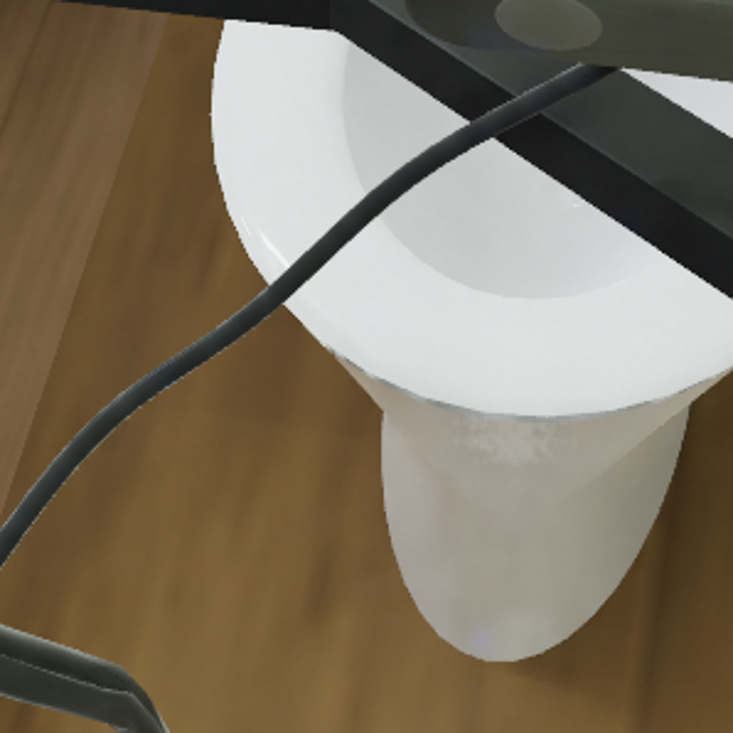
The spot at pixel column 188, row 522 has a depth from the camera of 1.6 meters.
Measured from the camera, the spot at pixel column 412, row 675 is 1.6 meters away.
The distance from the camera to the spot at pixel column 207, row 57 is 1.9 meters.
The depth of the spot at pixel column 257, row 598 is 1.6 meters.
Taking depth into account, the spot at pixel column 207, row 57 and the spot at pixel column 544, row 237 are 0.5 meters apart.
